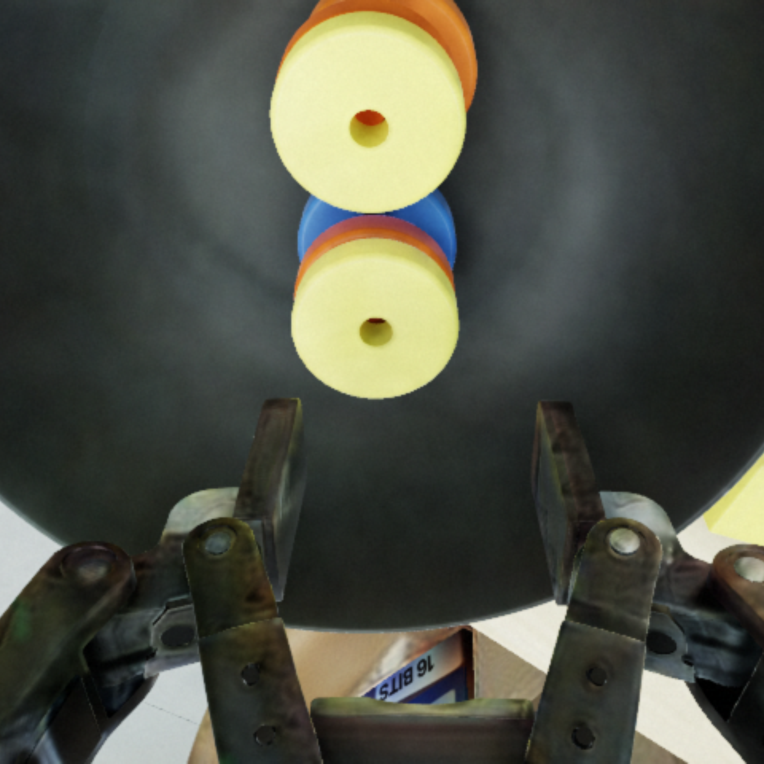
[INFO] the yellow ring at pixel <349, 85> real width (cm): 3.6
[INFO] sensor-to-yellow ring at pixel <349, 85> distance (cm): 15.0
